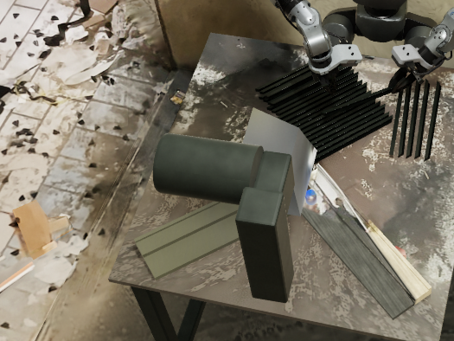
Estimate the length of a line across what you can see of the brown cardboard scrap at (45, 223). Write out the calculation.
Physical size ≈ 13.5 cm
Endpoints: (22, 235), (60, 216)
Size in pixels = √((60 − 22)² + (235 − 216)²) = 42 px
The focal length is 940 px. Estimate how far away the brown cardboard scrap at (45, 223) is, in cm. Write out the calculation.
Distance from the camera = focal length × physical size / size in pixels = 940 × 13.5 / 42 = 302.1 cm
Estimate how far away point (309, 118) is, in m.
2.29
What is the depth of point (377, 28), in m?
2.49
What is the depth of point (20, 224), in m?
3.10
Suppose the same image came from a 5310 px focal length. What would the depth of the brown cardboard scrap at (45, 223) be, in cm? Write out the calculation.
Distance from the camera = focal length × physical size / size in pixels = 5310 × 13.5 / 42 = 1706.8 cm
